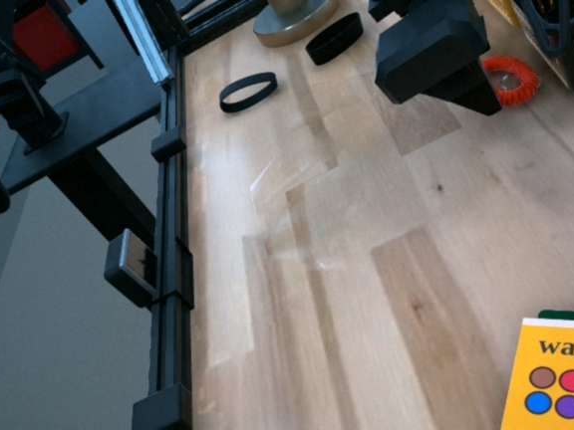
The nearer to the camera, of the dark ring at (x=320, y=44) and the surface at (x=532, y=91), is the surface at (x=532, y=91).
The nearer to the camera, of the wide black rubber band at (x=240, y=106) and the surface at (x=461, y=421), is the surface at (x=461, y=421).
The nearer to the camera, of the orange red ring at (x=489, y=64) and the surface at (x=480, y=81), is the surface at (x=480, y=81).
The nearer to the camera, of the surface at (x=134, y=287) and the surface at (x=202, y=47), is the surface at (x=134, y=287).
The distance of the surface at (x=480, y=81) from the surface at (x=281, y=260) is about 6.9 inches.
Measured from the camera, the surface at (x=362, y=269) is 15.7 inches away.
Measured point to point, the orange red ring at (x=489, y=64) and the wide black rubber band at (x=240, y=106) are 9.9 inches apart.
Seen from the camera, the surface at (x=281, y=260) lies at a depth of 17.4 inches.
